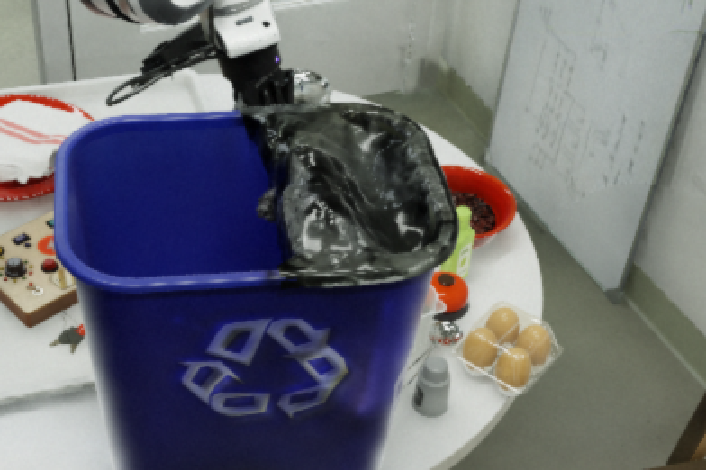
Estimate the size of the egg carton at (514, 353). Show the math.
Actual size ≈ 10.3 cm
Opposite edges: (477, 320), (540, 376)
Size in the image = sqrt((540 - 477)^2 + (376 - 320)^2) = 84 px
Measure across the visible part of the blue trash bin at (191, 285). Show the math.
Actual size ≈ 32.2 cm
Opposite edges: (84, 326), (430, 283)
Size in the image = sqrt((430 - 84)^2 + (326 - 283)^2) = 349 px
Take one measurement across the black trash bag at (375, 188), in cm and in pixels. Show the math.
Actual size ≈ 18.5 cm
Opposite edges: (257, 200), (446, 182)
Size in the image = sqrt((446 - 257)^2 + (200 - 182)^2) = 190 px
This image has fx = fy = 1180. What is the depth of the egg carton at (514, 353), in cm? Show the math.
Depth = focal length * actual size / size in the image = 1180 * 10.3 / 84 = 144.7 cm
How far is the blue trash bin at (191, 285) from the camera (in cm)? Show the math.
Depth = focal length * actual size / size in the image = 1180 * 32.2 / 349 = 108.9 cm
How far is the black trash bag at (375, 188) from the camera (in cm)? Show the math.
Depth = focal length * actual size / size in the image = 1180 * 18.5 / 190 = 114.9 cm
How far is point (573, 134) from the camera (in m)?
2.70
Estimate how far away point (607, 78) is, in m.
2.55
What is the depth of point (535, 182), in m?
2.89
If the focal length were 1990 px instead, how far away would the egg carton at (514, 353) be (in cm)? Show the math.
Depth = focal length * actual size / size in the image = 1990 * 10.3 / 84 = 244.0 cm
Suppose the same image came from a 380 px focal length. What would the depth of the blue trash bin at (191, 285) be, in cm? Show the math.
Depth = focal length * actual size / size in the image = 380 * 32.2 / 349 = 35.1 cm
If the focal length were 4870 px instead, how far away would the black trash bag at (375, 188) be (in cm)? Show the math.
Depth = focal length * actual size / size in the image = 4870 * 18.5 / 190 = 474.2 cm
